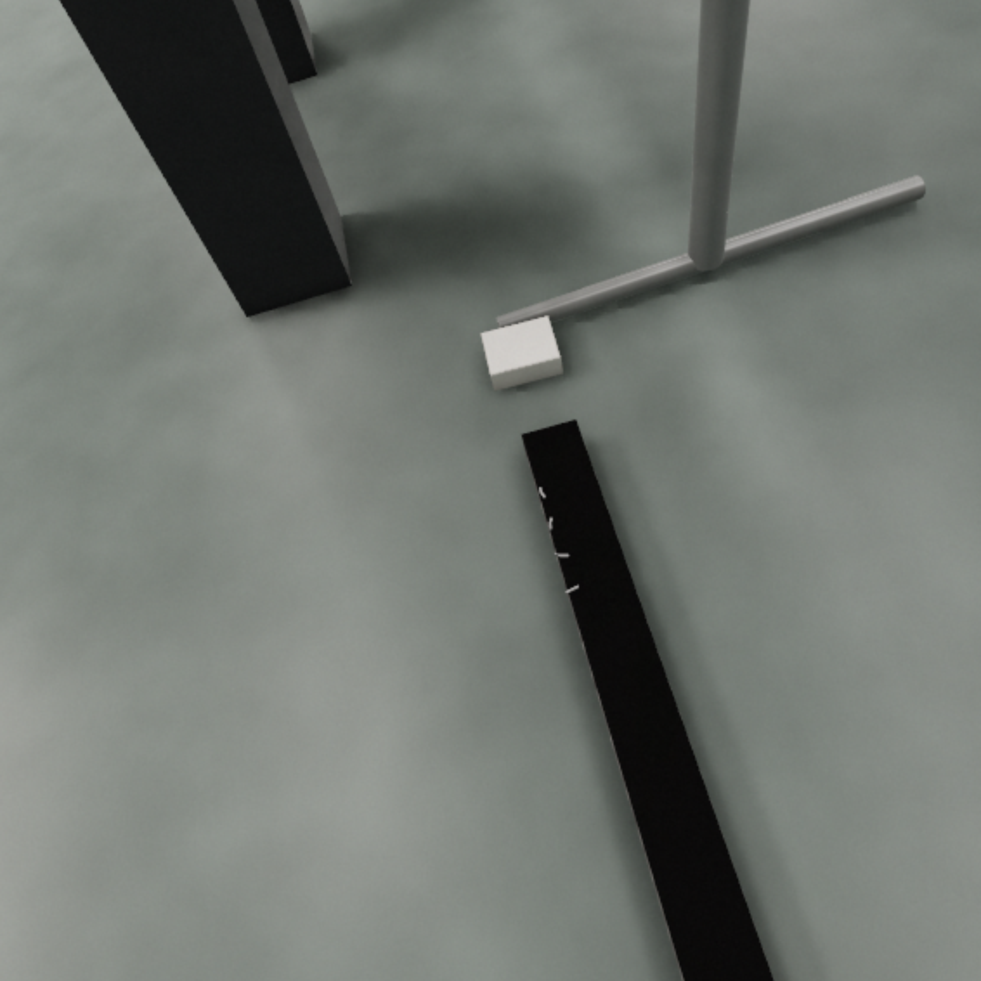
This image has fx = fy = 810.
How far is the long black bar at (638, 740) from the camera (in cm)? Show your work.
Physical span: about 5.6 cm
Edge pixels: (613, 749), (684, 725)
Span in pixels = sqrt((684 - 613)^2 + (749 - 725)^2) = 75 px
Depth = focal length * physical span / span in pixels = 810 * 5.6 / 75 = 60.5 cm
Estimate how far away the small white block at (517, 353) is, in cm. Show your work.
Physical span: about 7.4 cm
Edge pixels: (487, 361), (556, 344)
Span in pixels = sqrt((556 - 487)^2 + (361 - 344)^2) = 71 px
Depth = focal length * physical span / span in pixels = 810 * 7.4 / 71 = 84.4 cm
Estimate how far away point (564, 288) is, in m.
0.923
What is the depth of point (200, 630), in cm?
79.3
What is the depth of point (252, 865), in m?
0.662
